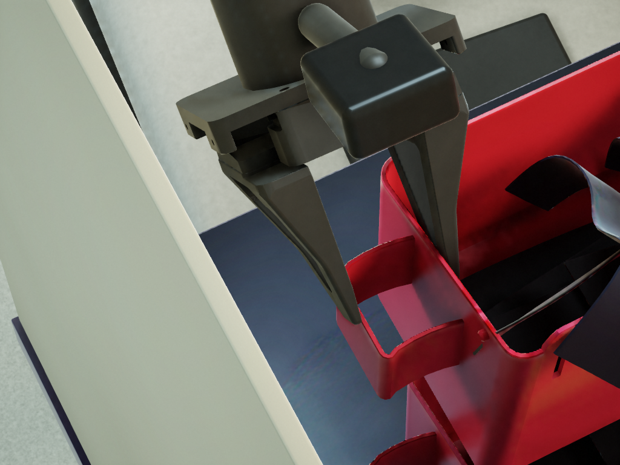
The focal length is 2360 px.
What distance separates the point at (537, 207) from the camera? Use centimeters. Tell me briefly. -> Looks like 106 cm.
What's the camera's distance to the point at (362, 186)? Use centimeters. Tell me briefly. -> Approximately 126 cm.
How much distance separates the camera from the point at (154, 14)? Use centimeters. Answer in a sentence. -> It's about 194 cm away.
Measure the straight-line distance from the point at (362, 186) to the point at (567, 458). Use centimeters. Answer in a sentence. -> They're about 22 cm apart.
